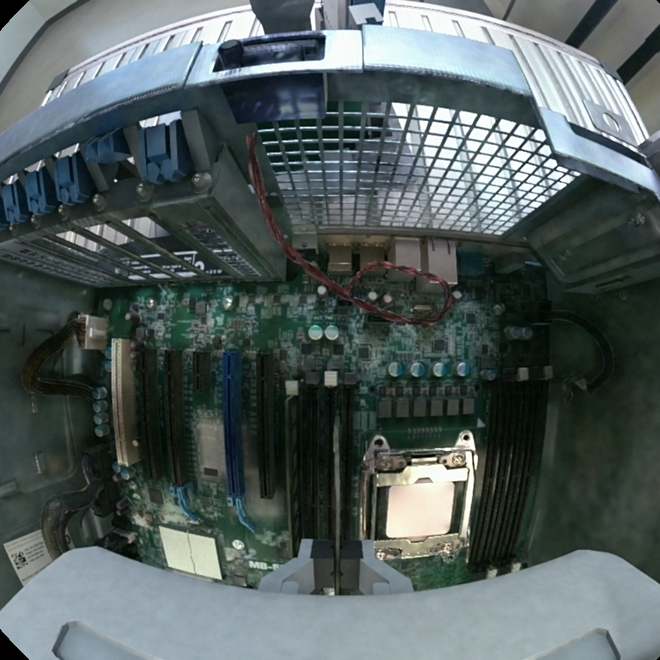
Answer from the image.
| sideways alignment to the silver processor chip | 60 mm to the right |
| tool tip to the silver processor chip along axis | 51 mm |
